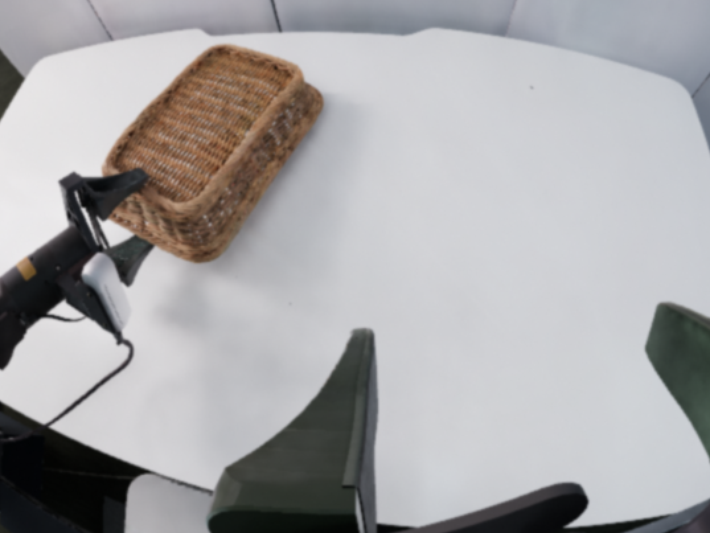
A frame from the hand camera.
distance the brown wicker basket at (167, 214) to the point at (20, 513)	435 mm
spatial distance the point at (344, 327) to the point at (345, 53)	415 mm
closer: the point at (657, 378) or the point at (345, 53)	the point at (657, 378)
